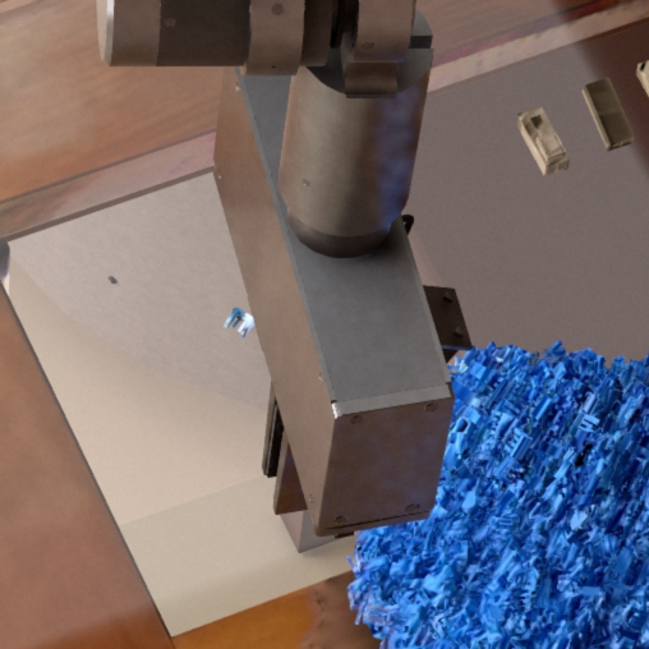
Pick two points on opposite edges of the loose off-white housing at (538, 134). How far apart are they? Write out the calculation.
True size ≈ 2.9 cm
Opposite edges: (526, 111), (559, 171)
Size in pixels = √((559 - 526)² + (171 - 111)²) = 68 px
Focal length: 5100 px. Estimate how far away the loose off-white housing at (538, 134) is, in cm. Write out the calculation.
Distance from the camera = focal length × true size / size in pixels = 5100 × 2.9 / 68 = 217.5 cm
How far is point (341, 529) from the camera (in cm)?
184.0
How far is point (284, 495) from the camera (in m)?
1.951
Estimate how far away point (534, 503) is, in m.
2.002
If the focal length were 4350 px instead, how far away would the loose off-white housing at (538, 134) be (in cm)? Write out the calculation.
Distance from the camera = focal length × true size / size in pixels = 4350 × 2.9 / 68 = 185.5 cm
